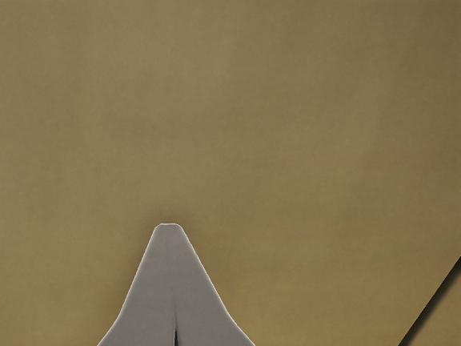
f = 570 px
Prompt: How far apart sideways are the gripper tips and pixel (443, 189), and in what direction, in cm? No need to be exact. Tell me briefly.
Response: I'd say 5 cm to the right.

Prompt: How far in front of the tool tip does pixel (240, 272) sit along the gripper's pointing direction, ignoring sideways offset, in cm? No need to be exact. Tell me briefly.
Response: 1 cm or so.

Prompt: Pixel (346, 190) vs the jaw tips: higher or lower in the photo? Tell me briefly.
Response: Pixel (346, 190) is higher in the photo.

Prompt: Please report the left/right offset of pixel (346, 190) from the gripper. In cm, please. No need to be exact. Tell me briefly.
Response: It comes to 4 cm to the right.

